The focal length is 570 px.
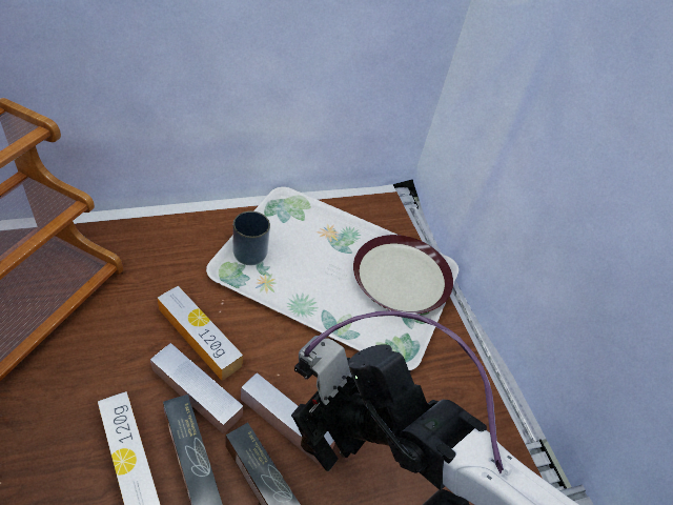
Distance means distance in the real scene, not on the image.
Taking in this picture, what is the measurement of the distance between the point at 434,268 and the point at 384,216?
181 mm

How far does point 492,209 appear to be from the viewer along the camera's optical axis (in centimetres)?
106.8

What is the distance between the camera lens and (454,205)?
1.197 meters

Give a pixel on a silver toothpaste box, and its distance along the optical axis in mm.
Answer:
(203, 388), 903 mm

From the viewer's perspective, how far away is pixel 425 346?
1.041m

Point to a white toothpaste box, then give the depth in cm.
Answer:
(120,438), 83.2 cm

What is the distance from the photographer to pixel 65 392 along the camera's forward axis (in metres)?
0.905

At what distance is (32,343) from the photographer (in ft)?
3.025

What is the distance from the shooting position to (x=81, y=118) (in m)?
1.018

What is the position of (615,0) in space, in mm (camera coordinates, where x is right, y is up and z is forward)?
(366, 330, 747)

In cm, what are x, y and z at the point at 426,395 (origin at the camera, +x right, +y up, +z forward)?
(15.7, -24.9, 99.6)

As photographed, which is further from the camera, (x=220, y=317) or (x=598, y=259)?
(x=220, y=317)

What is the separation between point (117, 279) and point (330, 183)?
1.685 ft

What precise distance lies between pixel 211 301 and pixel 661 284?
0.730 meters

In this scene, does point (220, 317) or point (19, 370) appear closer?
point (19, 370)

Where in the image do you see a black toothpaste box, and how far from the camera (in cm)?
(200,481), 80.2 cm

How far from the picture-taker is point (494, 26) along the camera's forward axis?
1004mm

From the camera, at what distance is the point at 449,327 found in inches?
43.33

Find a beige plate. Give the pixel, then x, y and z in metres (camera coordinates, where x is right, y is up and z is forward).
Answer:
(408, 286), at (0.144, -0.069, 1.143)

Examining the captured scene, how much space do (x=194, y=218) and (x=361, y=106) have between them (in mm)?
418

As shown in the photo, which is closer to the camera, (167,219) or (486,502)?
(486,502)

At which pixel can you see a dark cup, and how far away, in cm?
[243, 246], 107.9 cm
